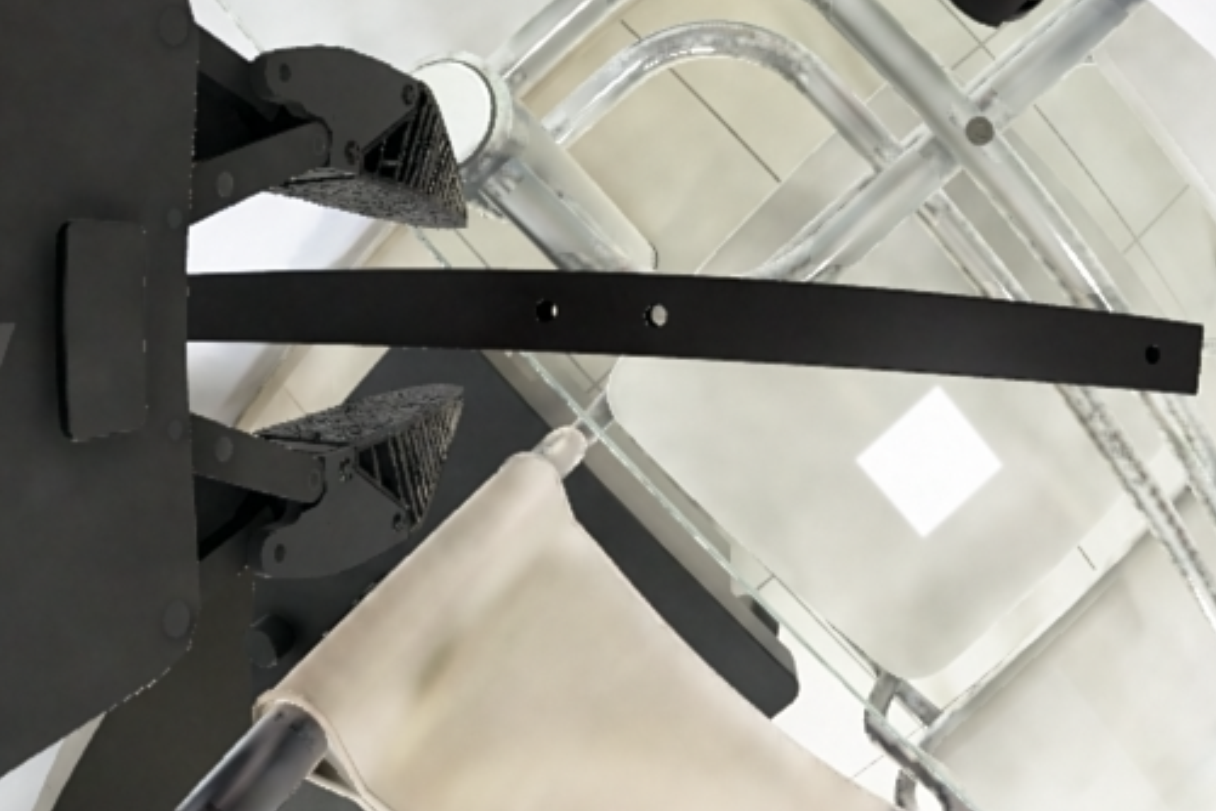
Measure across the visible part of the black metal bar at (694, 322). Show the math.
Actual span ≈ 2.5 cm
Edges: (692, 359), (697, 274)
Span in pixels = √((697 - 692)² + (359 - 274)²) = 85 px
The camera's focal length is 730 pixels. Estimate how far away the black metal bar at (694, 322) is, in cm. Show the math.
Depth = focal length · actual span / span in pixels = 730 · 2.5 / 85 = 21.5 cm
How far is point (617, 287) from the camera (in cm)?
21.0
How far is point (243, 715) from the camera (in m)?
1.103
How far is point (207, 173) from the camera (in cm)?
8.1
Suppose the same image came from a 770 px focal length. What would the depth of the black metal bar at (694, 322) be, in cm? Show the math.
Depth = focal length · actual span / span in pixels = 770 · 2.5 / 85 = 22.6 cm
